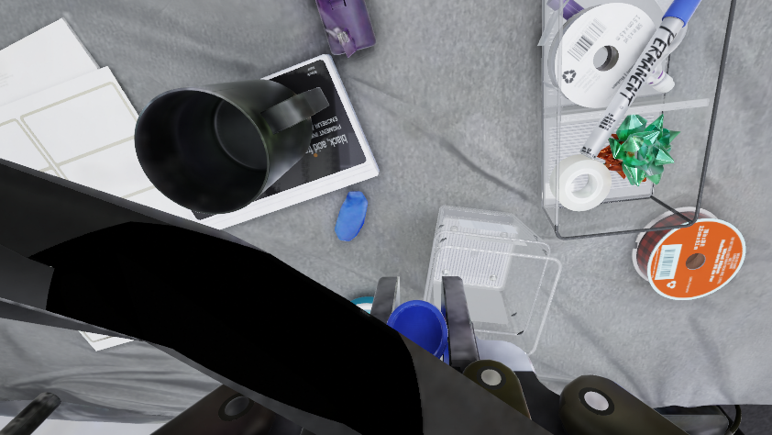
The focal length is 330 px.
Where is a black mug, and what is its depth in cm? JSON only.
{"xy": [204, 168], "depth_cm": 24.9}
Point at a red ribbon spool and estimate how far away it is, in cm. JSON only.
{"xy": [670, 265], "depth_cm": 34.7}
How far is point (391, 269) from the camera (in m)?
0.375
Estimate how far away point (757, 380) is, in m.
0.438
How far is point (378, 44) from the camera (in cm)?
29.8
